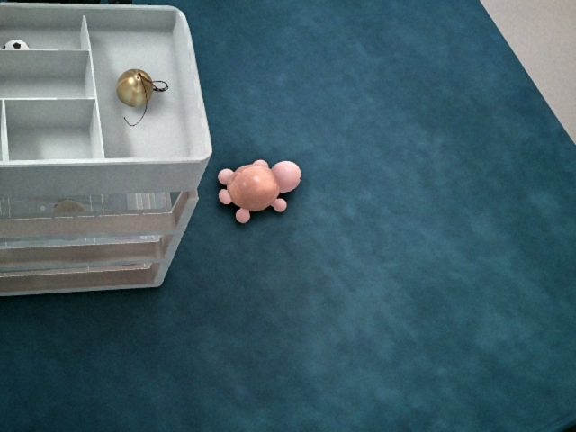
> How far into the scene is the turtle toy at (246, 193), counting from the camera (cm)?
103.8
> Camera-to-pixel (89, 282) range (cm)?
97.6
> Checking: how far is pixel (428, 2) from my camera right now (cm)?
123.6
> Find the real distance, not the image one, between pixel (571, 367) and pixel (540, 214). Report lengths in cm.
17.0
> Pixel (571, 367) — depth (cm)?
108.3
